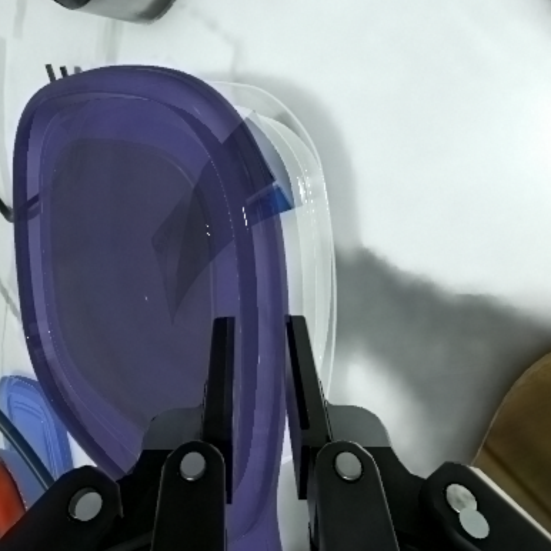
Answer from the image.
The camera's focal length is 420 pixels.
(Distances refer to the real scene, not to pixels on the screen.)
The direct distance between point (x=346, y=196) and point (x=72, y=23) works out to 23 centimetres.
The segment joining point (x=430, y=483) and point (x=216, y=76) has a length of 19 centimetres.
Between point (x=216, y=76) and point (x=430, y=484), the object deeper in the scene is point (x=216, y=76).
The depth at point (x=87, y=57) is 25 centimetres.
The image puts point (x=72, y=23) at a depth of 25 centimetres.
